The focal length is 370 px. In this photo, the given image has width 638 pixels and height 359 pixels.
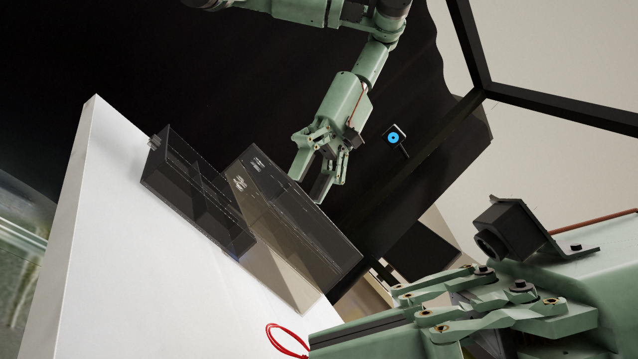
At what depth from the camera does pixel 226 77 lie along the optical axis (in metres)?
1.371

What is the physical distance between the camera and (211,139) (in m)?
1.450

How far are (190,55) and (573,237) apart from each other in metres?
1.349

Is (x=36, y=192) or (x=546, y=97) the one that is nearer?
(x=36, y=192)

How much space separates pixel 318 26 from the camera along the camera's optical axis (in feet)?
2.154

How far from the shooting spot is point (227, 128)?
1458 mm

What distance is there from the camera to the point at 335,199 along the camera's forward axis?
74.38 inches

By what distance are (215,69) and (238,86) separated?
0.103 metres

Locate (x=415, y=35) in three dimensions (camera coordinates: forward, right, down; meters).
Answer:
(1.681, 0.443, -0.660)

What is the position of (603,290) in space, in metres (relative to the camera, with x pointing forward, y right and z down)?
(0.145, 0.113, 0.044)

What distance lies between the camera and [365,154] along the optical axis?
191.1 cm

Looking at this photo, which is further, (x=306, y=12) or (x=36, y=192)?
(x=36, y=192)

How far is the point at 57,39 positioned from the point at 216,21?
496mm

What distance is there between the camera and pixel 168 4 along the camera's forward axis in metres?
1.223

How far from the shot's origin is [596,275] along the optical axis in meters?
0.153

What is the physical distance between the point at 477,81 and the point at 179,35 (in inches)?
53.17

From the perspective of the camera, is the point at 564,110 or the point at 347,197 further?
the point at 347,197
